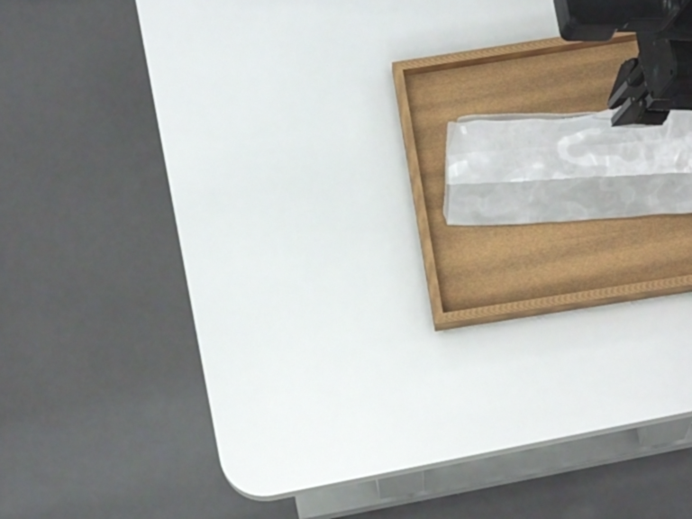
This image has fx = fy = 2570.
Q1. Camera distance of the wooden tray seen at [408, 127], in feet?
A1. about 7.0 feet

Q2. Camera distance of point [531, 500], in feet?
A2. about 9.4 feet

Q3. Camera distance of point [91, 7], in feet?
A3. about 10.0 feet

